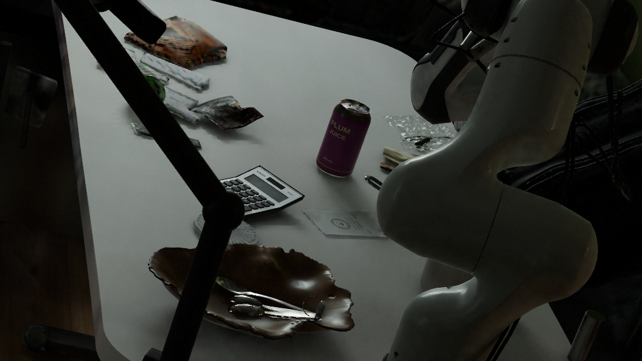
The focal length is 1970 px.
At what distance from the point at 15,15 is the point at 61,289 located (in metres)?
0.59

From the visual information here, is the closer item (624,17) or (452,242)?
(452,242)

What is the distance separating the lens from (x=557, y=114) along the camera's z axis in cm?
224.3

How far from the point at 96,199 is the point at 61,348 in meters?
1.07

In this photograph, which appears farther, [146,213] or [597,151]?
[597,151]

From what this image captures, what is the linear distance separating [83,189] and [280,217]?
12.66 inches

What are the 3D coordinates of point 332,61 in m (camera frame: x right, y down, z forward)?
(0.023, -0.232, 3.859)

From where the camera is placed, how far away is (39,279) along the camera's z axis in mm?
4258

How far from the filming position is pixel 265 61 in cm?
374.1

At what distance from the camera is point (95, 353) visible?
156.81 inches

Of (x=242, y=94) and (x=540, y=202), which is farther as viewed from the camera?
(x=242, y=94)

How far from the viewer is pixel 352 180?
3.35 m

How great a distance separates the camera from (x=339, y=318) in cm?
276.5

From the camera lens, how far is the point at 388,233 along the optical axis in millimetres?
2223

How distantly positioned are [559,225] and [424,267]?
84.5cm

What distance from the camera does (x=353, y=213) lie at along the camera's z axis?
3217 millimetres

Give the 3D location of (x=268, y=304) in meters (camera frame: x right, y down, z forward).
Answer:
(-0.075, 0.176, 2.804)
